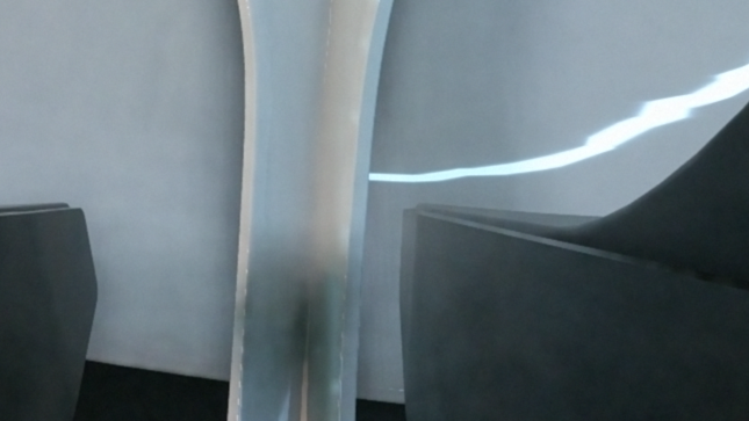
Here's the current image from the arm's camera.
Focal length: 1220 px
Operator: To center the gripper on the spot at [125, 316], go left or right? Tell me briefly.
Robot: Left, as far as I can tell.
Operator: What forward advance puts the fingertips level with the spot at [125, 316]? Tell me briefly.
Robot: Something like 1.0 centimetres.
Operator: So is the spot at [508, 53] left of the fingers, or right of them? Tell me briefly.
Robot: Right, no doubt.
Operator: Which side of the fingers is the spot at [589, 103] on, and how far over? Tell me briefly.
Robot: 3.8 centimetres right, roughly.
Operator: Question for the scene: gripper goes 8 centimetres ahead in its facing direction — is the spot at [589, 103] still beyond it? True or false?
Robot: False
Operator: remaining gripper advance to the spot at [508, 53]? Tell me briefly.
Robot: Something like 3.7 centimetres.
